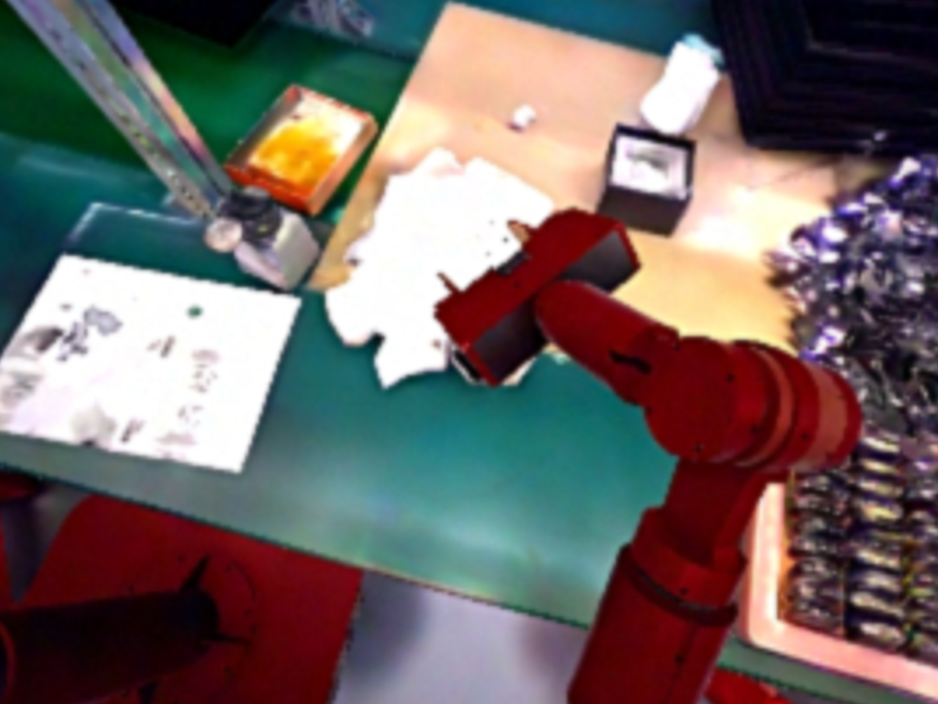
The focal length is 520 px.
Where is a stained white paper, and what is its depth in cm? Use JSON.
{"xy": [211, 390], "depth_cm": 54.3}
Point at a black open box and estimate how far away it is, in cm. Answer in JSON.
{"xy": [635, 183], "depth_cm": 62.5}
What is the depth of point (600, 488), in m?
0.55
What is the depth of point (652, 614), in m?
0.25
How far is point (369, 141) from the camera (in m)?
0.69
